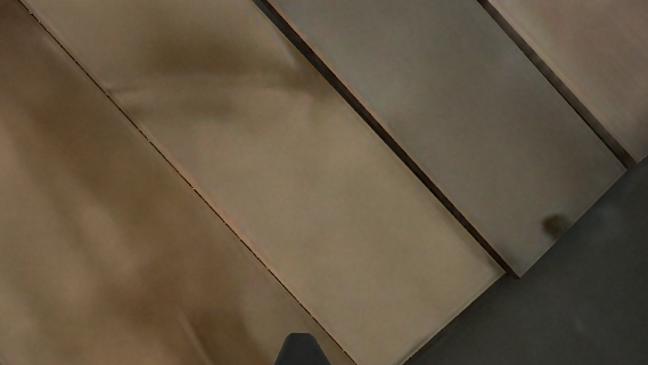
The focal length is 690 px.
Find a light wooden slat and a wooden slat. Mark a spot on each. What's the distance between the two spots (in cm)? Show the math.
Light wooden slat: at (341, 265), depth ≈ 21.4 cm
Wooden slat: at (502, 122), depth ≈ 21.7 cm
Offset in the image plane ≈ 6.8 cm
Depth offset = 21.7 − 21.4 = 0.3 cm
Total distance = √(offset in the image plane² + depth offset²) = √(6.8² + 0.3²) = 6.8 cm
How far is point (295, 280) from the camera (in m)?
0.213
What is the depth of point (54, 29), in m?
0.217
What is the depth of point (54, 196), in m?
0.214
